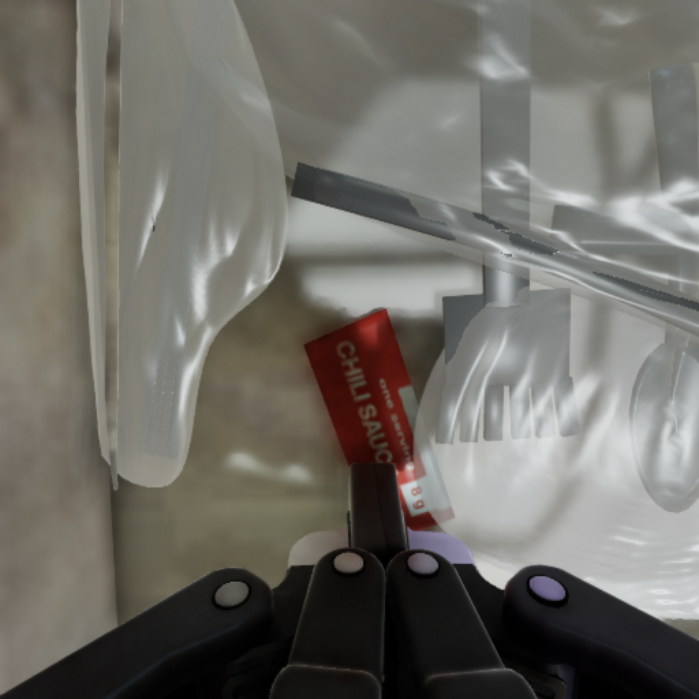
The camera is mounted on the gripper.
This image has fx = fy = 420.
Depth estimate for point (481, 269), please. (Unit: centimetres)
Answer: It's roughly 11.7 cm from the lens.
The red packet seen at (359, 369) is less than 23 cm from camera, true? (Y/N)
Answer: Y
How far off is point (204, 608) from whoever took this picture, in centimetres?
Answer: 6.0 cm, roughly.
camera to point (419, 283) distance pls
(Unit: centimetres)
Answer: Point (419, 283) sits about 11.7 cm away.
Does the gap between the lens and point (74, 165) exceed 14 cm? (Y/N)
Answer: N
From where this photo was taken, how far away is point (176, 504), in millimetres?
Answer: It's about 129 mm away.
